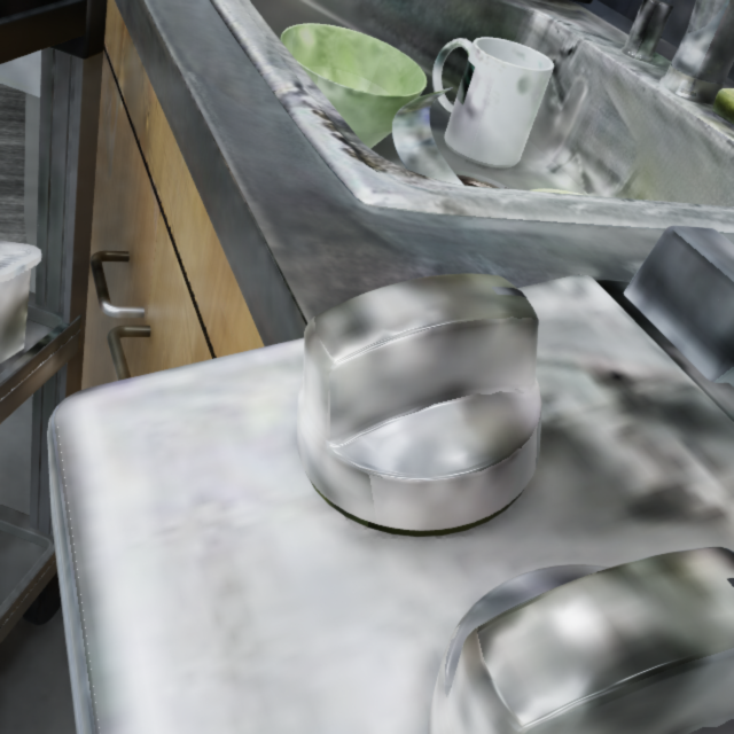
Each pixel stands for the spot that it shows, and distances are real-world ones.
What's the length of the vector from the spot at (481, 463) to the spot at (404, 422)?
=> 0.6 inches
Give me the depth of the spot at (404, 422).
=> 6.2 inches
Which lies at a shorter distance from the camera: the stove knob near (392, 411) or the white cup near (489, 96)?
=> the stove knob
